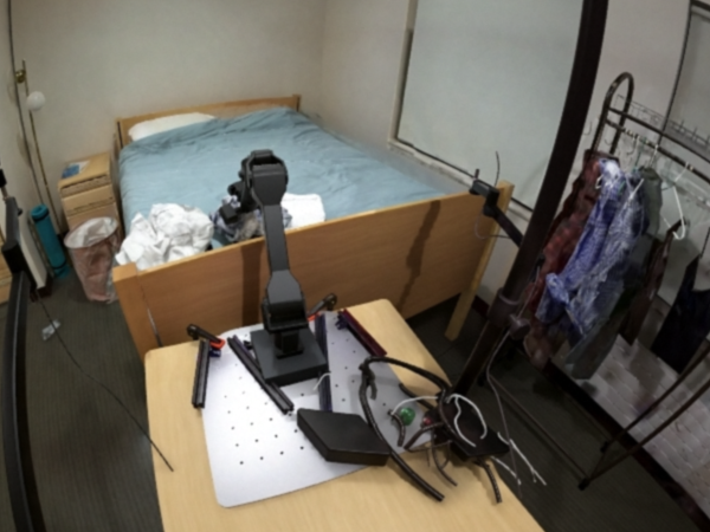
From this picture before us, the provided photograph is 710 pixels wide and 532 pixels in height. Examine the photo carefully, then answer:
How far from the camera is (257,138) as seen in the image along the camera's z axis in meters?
2.162

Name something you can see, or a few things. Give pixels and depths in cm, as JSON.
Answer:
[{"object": "nightstand", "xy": [73, 193], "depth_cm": 171.8}, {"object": "power brick", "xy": [318, 428], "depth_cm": 58.8}]

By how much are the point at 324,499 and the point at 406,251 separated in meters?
0.916

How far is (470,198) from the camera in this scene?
1.353m

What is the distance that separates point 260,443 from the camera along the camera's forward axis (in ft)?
1.963

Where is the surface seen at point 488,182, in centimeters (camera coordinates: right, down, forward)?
(83.9, -52.5, 203.9)

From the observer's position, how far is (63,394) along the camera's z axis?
4.199 ft

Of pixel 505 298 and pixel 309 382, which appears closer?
pixel 505 298

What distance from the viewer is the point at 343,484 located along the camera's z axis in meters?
0.563

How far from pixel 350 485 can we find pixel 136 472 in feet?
3.871

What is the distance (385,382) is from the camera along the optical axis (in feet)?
2.493

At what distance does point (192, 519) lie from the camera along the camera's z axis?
0.453 meters

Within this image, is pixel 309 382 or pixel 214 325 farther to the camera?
pixel 214 325

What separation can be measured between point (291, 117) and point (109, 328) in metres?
1.936

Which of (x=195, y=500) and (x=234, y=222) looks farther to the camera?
(x=234, y=222)

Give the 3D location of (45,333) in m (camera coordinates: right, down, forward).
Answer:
(-1.923, 0.409, 1.525)

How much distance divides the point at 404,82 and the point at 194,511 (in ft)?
8.640

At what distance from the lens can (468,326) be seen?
7.053 feet
